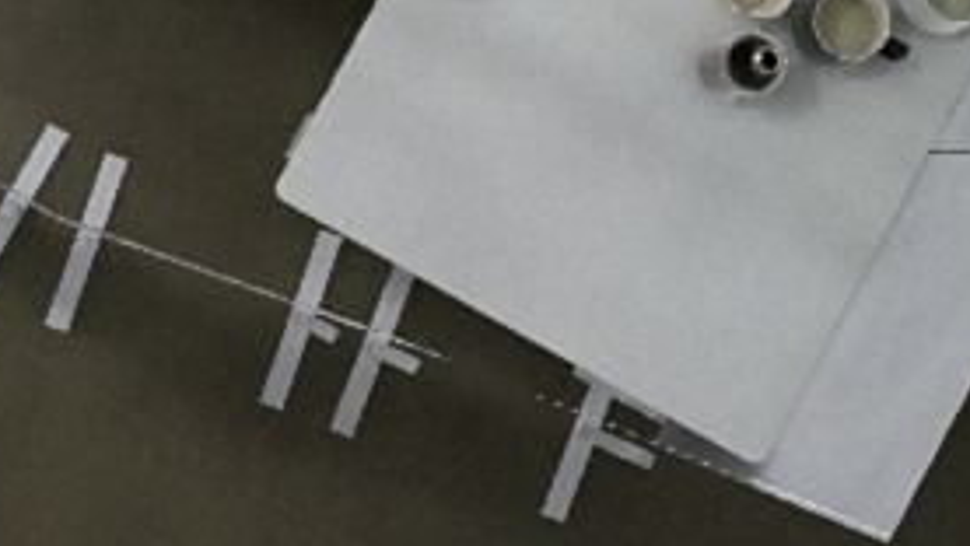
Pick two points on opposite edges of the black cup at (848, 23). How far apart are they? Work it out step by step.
Real span ≈ 10.5 cm
Endpoints: (791, 31), (888, 19)
Apparent span = sqrt((888 - 791)^2 + (31 - 19)^2) = 98 px
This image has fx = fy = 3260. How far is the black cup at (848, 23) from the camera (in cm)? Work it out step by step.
Depth = focal length * real span / apparent span = 3260 * 10.5 / 98 = 349.3 cm
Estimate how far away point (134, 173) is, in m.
4.30
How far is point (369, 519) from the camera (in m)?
4.26
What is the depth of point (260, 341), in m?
4.28
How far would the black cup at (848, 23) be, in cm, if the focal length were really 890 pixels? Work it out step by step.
Depth = focal length * real span / apparent span = 890 * 10.5 / 98 = 95.4 cm
